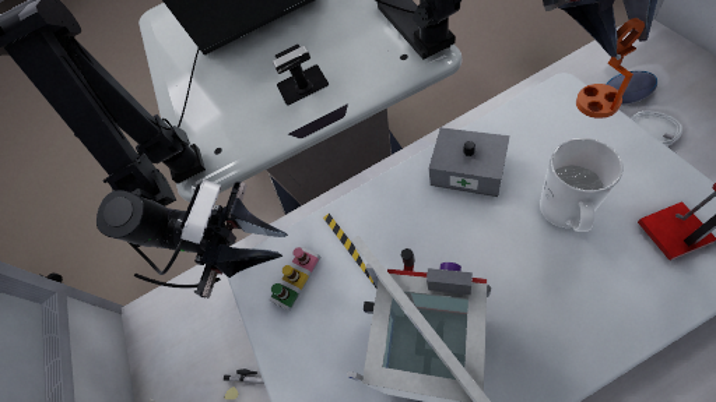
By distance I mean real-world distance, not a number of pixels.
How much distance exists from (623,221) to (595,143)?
146mm

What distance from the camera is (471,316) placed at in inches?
16.14

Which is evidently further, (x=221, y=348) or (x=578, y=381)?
(x=221, y=348)

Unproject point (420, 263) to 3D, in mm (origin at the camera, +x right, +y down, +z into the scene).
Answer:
(98, 98, 630)

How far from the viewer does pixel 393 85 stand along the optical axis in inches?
34.52

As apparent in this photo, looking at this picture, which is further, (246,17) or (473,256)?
(246,17)

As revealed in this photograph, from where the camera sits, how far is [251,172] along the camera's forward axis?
863mm

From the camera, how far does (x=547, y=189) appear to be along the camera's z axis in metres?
0.56

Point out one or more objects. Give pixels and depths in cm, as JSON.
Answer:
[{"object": "white box", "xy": [428, 356], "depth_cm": 40.2}, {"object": "carrier", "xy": [599, 95], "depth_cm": 54.5}, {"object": "white cup", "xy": [576, 194], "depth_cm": 51.3}, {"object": "pen", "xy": [227, 377], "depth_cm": 65.5}, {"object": "vial holder", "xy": [301, 268], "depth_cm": 65.2}, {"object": "gray box", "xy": [480, 158], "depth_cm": 63.3}]

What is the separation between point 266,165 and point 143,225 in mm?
393

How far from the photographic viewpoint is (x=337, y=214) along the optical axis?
27.73 inches

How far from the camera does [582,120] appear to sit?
69.2cm

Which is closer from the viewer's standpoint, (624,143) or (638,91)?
(624,143)

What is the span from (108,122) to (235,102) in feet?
1.41

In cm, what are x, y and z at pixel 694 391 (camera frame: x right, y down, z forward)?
(44.2, 25.1, 52.8)

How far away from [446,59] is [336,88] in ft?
0.83

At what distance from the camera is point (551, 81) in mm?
745

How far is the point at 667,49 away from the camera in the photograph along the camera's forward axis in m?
0.80
